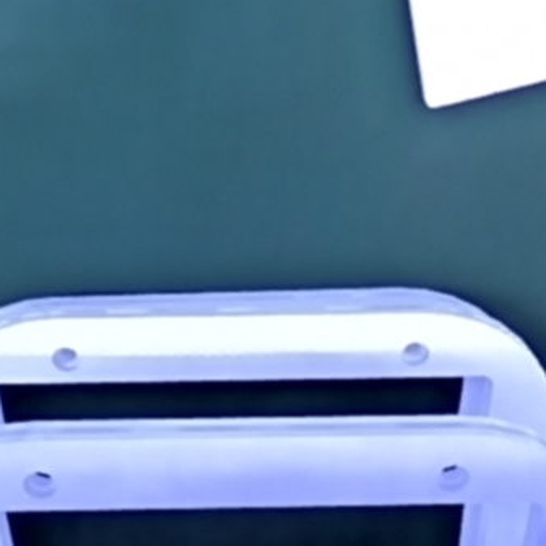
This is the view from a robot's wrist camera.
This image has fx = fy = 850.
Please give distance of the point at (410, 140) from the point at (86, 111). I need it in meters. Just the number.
0.040
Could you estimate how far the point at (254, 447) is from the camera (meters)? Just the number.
0.091
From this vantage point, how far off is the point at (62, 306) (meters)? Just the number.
0.111
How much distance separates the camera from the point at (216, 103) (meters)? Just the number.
0.106
